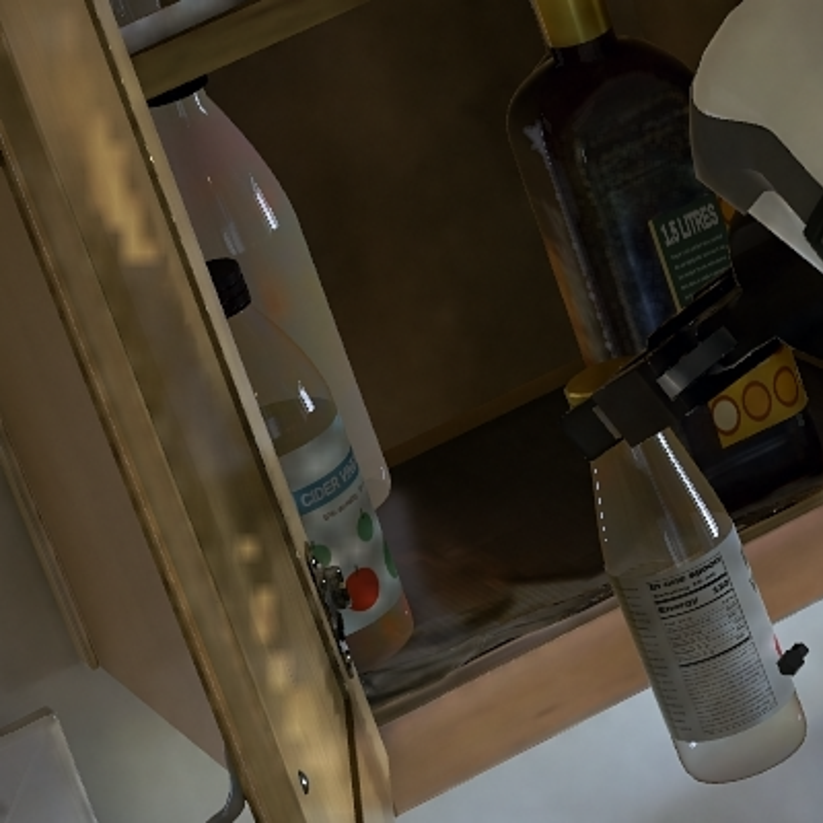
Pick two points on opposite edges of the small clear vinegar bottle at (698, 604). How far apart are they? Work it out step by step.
Physical size ≈ 5.4 cm
Opposite edges: (629, 630), (754, 583)
Size in pixels = √((754 − 629)² + (630 − 583)²) = 134 px
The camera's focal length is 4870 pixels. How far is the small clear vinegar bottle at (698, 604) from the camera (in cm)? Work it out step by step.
Distance from the camera = focal length × physical size / size in pixels = 4870 × 5.4 / 134 = 196.3 cm
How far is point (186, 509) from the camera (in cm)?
166.0
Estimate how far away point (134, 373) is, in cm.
164.1
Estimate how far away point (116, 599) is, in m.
2.224
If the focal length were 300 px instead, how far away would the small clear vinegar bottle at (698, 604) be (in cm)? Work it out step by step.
Distance from the camera = focal length × physical size / size in pixels = 300 × 5.4 / 134 = 12.1 cm
